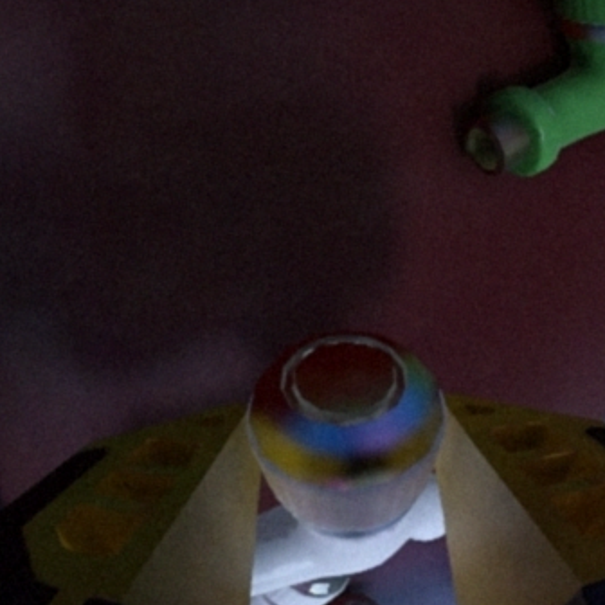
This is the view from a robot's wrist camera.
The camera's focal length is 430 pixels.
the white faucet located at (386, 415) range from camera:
6.9 cm
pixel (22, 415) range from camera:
11.5 cm
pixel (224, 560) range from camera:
6.4 cm
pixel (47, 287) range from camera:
10.2 cm
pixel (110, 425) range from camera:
12.8 cm
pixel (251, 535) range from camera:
8.2 cm
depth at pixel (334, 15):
9.6 cm
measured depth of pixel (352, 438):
6.7 cm
